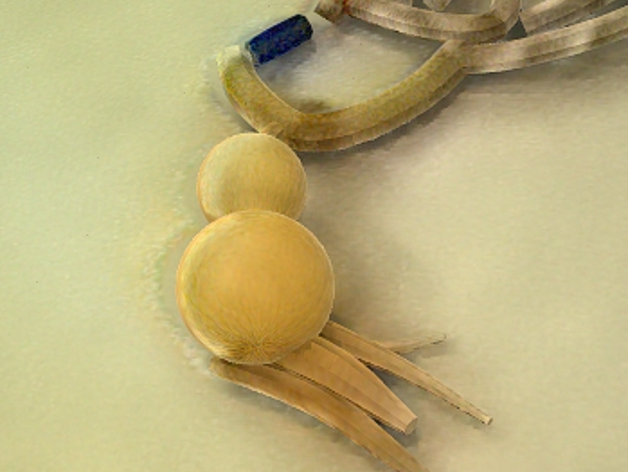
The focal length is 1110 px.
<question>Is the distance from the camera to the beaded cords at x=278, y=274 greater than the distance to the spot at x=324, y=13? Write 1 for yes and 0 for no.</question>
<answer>0</answer>
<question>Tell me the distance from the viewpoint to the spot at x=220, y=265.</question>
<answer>I'd say 170 millimeters.</answer>
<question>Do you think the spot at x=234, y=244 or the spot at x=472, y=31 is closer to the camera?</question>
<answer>The spot at x=234, y=244 is closer.</answer>
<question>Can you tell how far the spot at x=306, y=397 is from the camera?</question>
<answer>The camera is 173 millimeters from the spot at x=306, y=397.</answer>
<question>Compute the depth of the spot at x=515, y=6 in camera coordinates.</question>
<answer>Roughly 208 millimeters from the viewpoint.</answer>
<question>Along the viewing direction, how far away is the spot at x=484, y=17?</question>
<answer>Somewhere near 205 millimeters.</answer>
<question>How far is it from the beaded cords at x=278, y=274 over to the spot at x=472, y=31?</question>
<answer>It's about 66 millimeters.</answer>
